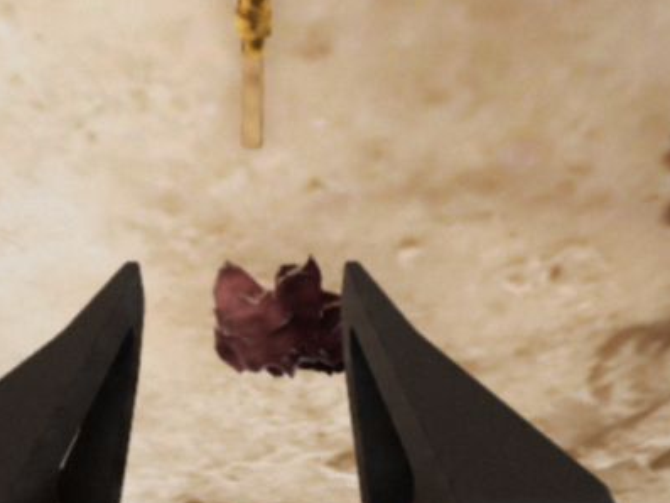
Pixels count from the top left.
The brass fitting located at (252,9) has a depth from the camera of 254 millimetres.
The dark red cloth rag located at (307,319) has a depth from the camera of 354 millimetres.
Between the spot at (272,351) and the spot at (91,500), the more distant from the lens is the spot at (272,351).
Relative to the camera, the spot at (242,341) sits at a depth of 363 millimetres.
